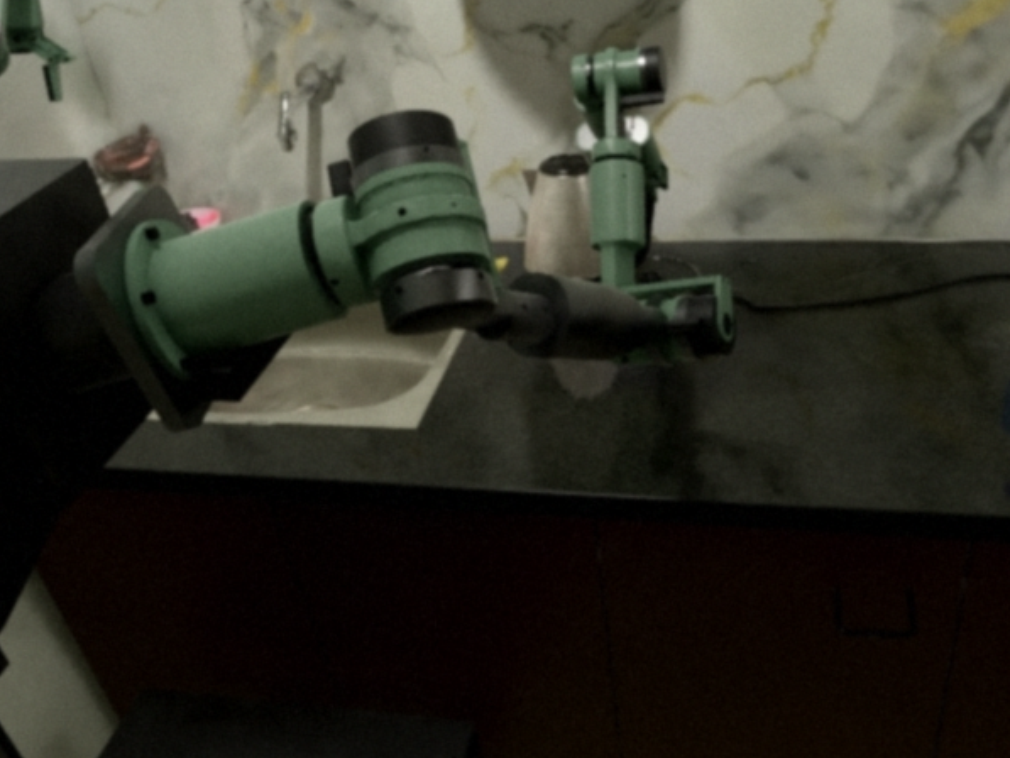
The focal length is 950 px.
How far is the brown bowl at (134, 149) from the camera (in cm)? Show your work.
True span ≈ 11.6 cm
Opposite edges: (103, 172), (158, 139)
Span in the image = √((158 − 103)² + (172 − 139)²) = 64 px
Depth = focal length × true span / span in the image = 950 × 11.6 / 64 = 172.2 cm
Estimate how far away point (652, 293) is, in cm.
104.4
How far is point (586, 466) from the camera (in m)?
1.166
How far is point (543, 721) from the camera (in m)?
1.433
